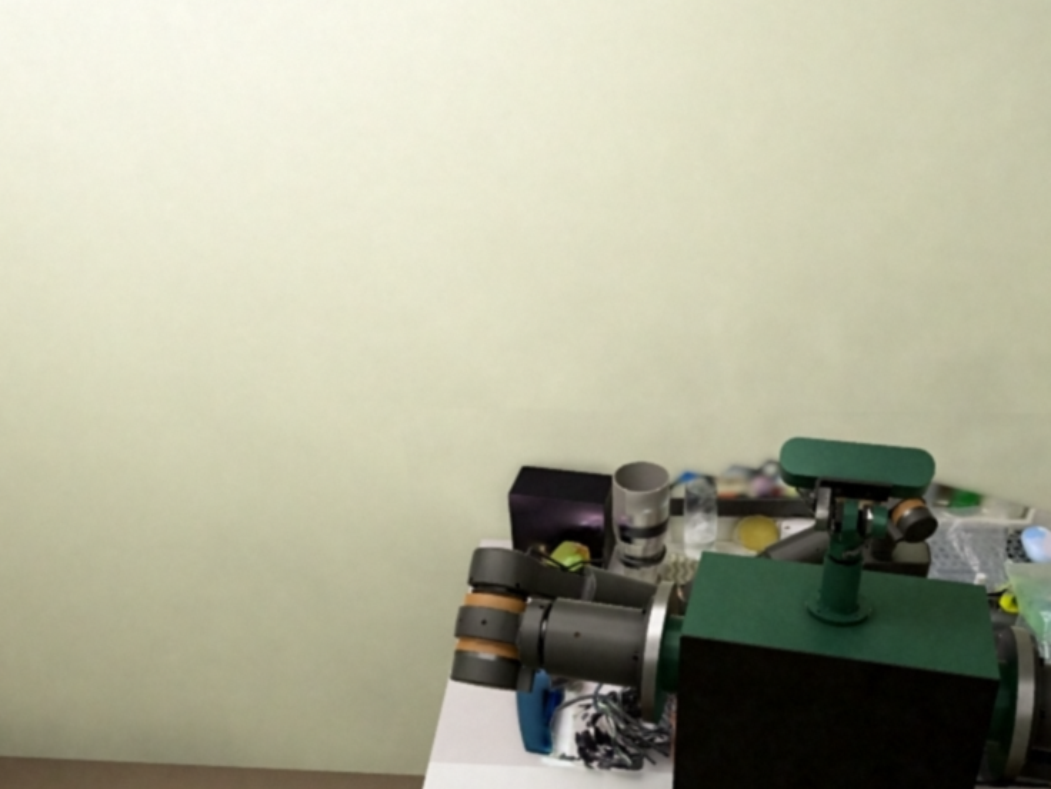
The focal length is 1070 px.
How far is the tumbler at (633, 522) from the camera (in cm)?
188.7
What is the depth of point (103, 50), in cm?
166.9
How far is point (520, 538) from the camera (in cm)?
201.8
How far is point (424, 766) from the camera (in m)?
2.569
